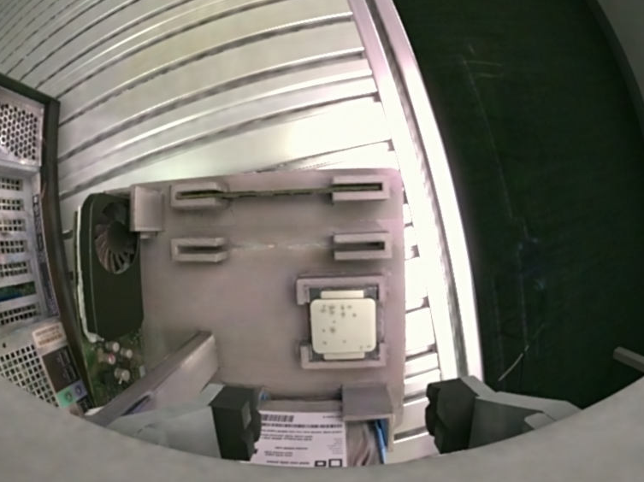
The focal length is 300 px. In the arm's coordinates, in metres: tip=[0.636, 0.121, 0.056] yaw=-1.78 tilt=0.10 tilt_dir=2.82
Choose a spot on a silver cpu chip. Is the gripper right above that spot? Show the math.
Silver cpu chip: at (336, 325)
Going straight down, the gripper lands at: (339, 310)
Offset right in the image ≈ -0.002 m
Offset up in the image ≈ -0.011 m
Image right, in the arm's axes = (cos(yaw), sin(yaw)) = (cos(-1.78), sin(-1.78)) = (-0.208, -0.978)
Image up, in the arm's axes = (-sin(yaw), cos(yaw)) = (0.978, -0.208)
Move = offset right × image right + offset up × image up = -0.002 × (-0.208, -0.978) + (-0.011) × (0.978, -0.208) = (-0.010, 0.004) m
Goal = tip + move = (0.636, 0.121) + (-0.010, 0.004) = (0.626, 0.125) m
Distance to move = √((-0.010)² + 0.004²) = 0.011 m
Lined up (within 0.02 m)? 0.011 < 0.02, so yes
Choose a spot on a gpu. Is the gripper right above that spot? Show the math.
Gpu: at (109, 288)
Going straight down, the gripper lands at: (339, 310)
Offset right in the image ≈ -0.140 m
Offset up in the image ≈ 0.019 m
Image right, in the arm's axes = (cos(yaw), sin(yaw)) = (cos(-1.78), sin(-1.78)) = (-0.208, -0.978)
Image up, in the arm's axes = (-sin(yaw), cos(yaw)) = (0.978, -0.208)
Move = offset right × image right + offset up × image up = -0.140 × (-0.208, -0.978) + 0.019 × (0.978, -0.208) = (0.048, 0.133) m
Goal = tip + move = (0.636, 0.121) + (0.048, 0.133) = (0.684, 0.254) m
Distance to move = √(0.048² + 0.133²) = 0.141 m
Lined up (within 0.02 m)? 0.141 ≥ 0.02, so no
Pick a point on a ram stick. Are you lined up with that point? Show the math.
Ram stick: at (273, 192)
Going straight down, the gripper lands at: (339, 310)
Offset right in the image ≈ -0.039 m
Offset up in the image ≈ 0.077 m
Image right, in the arm's axes = (cos(yaw), sin(yaw)) = (cos(-1.78), sin(-1.78)) = (-0.208, -0.978)
Image up, in the arm's axes = (-sin(yaw), cos(yaw)) = (0.978, -0.208)
Move = offset right × image right + offset up × image up = -0.039 × (-0.208, -0.978) + 0.077 × (0.978, -0.208) = (0.083, 0.022) m
Goal = tip + move = (0.636, 0.121) + (0.083, 0.022) = (0.719, 0.143) m
Distance to move = √(0.083² + 0.022²) = 0.086 m
Lined up (within 0.02 m)? 0.086 ≥ 0.02, so no
